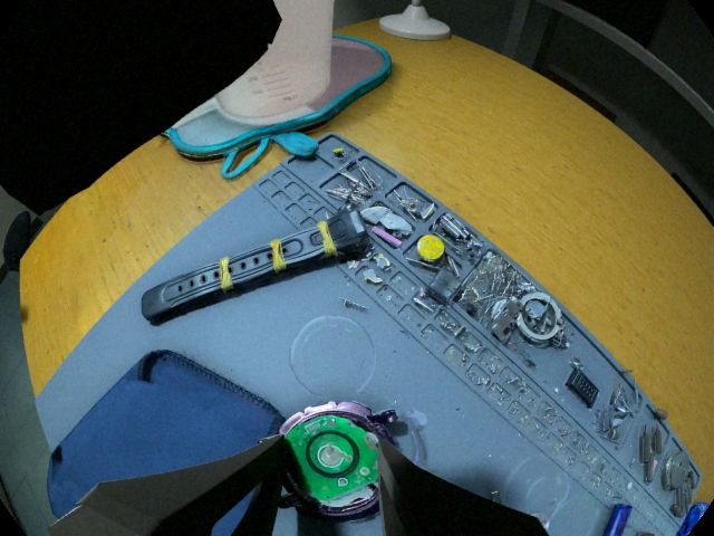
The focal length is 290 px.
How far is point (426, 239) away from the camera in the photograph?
0.15m

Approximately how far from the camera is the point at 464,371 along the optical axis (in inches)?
4.96

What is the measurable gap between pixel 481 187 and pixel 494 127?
7.8cm

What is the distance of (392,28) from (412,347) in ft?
1.25

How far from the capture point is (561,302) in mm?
142

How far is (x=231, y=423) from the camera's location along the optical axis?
0.369 ft

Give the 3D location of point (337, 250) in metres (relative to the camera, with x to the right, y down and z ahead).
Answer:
(-0.010, -0.009, 0.145)

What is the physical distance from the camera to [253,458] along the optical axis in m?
0.07

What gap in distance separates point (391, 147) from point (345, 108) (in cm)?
6.1

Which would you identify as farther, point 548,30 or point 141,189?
point 548,30

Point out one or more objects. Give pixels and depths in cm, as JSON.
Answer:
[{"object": "black watch strap", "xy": [319, 241], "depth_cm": 14.6}, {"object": "metal tubes", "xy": [450, 221], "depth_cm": 15.5}, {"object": "small black rectangular block", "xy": [578, 384], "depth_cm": 11.6}, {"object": "green circuit board", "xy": [311, 451], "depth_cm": 9.7}, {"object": "yellow disc", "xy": [431, 247], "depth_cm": 14.5}, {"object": "teal trimmed pot holder", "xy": [204, 130], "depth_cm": 19.9}]

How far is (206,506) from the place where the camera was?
0.04m

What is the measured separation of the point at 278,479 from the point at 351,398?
5.1 centimetres

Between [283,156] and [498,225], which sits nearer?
[498,225]

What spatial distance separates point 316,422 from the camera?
103mm

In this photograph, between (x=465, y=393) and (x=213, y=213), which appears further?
(x=213, y=213)

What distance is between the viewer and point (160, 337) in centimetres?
13.5

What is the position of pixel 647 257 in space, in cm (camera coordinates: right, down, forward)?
(23.5, -0.9, 15.3)
